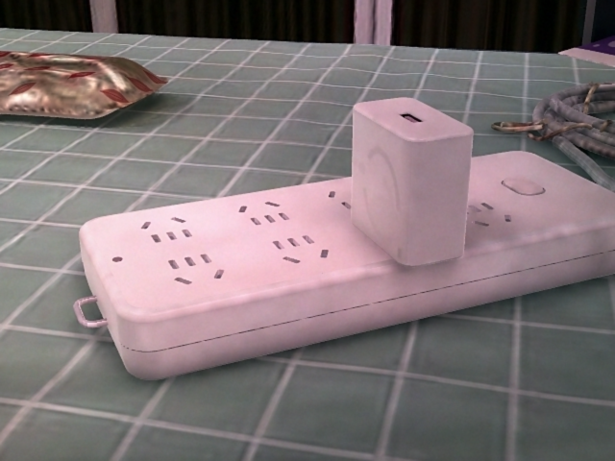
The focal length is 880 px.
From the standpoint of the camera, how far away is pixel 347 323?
33.2 cm

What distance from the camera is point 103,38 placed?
2.751 feet

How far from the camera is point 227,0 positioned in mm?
1282

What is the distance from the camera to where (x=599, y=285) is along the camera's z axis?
375 millimetres

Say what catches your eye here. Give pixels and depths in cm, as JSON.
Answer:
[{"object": "white power strip", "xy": [539, 228], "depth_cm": 36.0}, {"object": "power strip cable", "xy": [595, 171], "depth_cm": 48.5}, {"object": "white adapter", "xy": [414, 219], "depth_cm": 31.8}, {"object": "shiny patterned package", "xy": [24, 80], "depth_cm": 59.2}, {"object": "gray coiled power cord", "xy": [601, 141], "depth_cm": 51.9}, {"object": "purple toothpaste tube", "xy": [584, 53], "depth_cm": 41.6}]

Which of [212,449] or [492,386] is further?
[492,386]

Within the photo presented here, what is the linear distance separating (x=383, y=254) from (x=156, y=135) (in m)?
0.27

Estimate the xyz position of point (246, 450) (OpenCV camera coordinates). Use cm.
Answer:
(-1.9, 6.9, 27.5)

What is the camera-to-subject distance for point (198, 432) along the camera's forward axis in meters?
0.28

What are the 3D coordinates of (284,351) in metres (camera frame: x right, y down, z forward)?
(-0.008, 0.046, 0.328)

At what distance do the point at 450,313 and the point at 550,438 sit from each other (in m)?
0.08

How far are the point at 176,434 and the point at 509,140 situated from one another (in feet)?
1.13

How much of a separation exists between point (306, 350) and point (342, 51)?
19.84 inches

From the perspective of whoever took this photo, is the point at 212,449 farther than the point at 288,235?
No

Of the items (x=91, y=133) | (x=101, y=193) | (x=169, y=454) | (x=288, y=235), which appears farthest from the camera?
(x=91, y=133)

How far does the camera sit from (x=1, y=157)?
0.53 metres

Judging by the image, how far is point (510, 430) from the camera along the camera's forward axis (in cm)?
28.4

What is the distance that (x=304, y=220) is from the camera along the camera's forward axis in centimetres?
36.8
